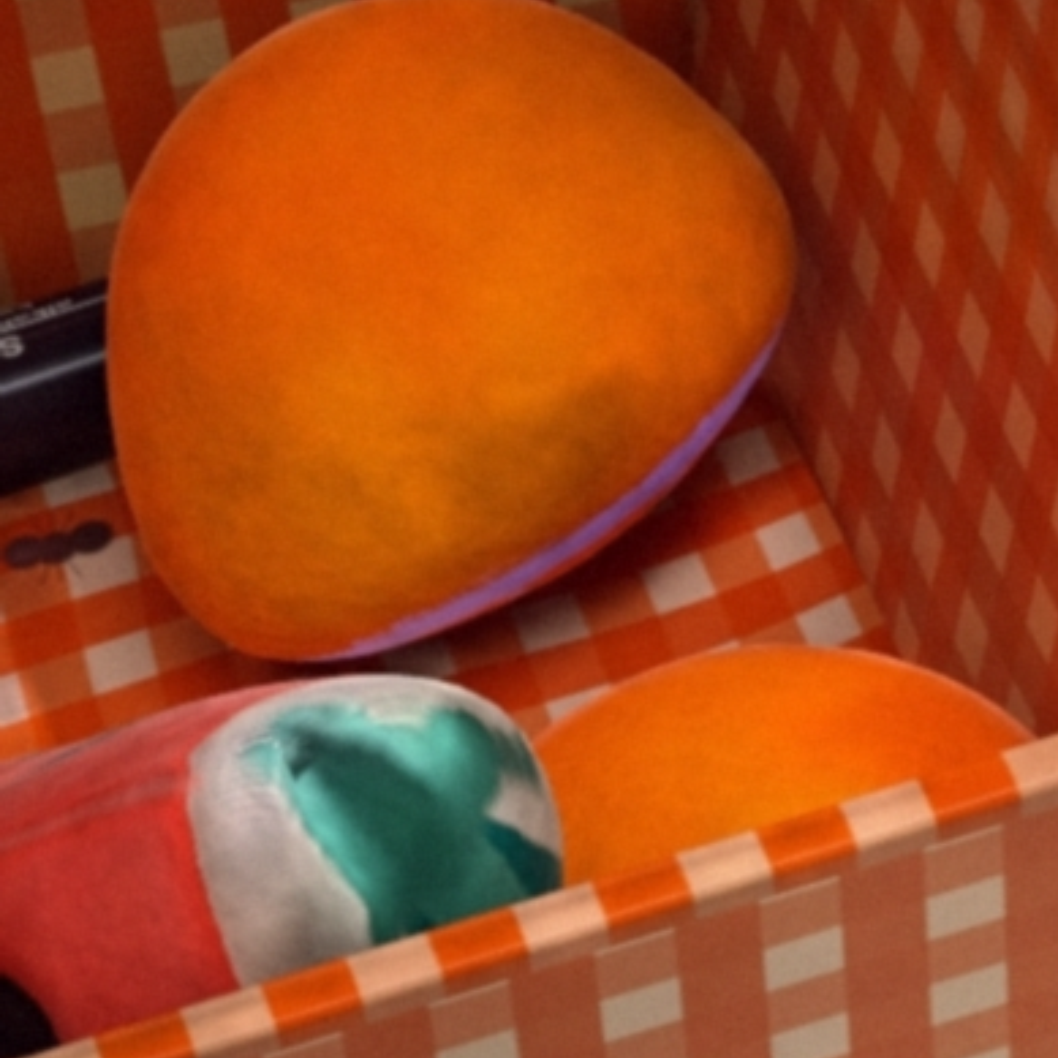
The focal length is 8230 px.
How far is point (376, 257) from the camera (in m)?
0.605
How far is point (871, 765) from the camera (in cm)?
56.5
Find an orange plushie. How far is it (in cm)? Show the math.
Location: (406, 349)
Edges: (155, 569), (662, 62)
Apparent span = √((662 - 155)² + (569 - 62)²) = 717 px
Physical span ≈ 5.4 cm
Distance = focal length · physical span / apparent span = 8230 · 5.4 / 717 = 62.0 cm
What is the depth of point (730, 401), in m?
0.618
